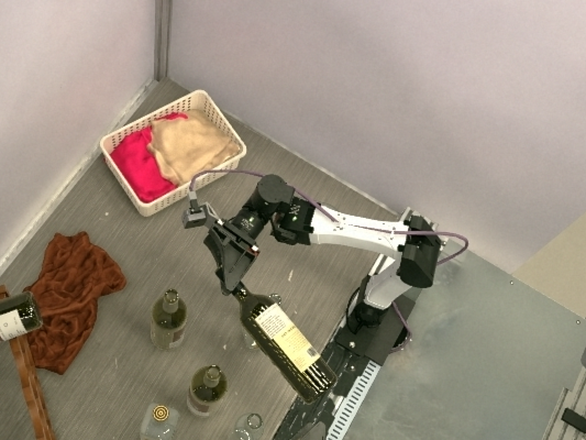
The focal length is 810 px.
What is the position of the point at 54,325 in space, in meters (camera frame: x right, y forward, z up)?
(-0.520, 1.759, -0.229)

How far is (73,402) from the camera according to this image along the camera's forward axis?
5.673 feet

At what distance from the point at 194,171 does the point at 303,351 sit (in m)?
0.647

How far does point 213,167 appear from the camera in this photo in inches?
76.26

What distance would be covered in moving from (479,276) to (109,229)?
0.904 meters

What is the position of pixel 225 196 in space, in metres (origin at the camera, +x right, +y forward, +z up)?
(-0.164, 1.982, 0.058)

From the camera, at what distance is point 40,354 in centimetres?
175.2

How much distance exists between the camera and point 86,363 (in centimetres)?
176.6

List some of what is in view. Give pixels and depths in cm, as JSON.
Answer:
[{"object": "dark wine bottle", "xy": [277, 327], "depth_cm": 143.4}, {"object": "beige cloth", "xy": [173, 144], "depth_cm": 191.2}, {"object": "brown wooden wine rack", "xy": [35, 410], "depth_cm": 147.4}, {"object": "brown cloth", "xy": [64, 327], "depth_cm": 176.2}]

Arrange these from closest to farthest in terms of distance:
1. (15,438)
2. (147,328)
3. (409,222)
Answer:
(409,222) → (15,438) → (147,328)

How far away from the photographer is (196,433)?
5.731ft

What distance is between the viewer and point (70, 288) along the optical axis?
1.812m

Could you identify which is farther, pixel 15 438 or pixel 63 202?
pixel 63 202

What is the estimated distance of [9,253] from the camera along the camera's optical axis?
1.856m

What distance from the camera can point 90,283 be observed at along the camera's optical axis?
1.781m

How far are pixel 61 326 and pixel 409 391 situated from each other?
79.4cm

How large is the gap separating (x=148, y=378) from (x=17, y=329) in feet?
1.269

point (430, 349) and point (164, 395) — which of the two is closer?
point (164, 395)
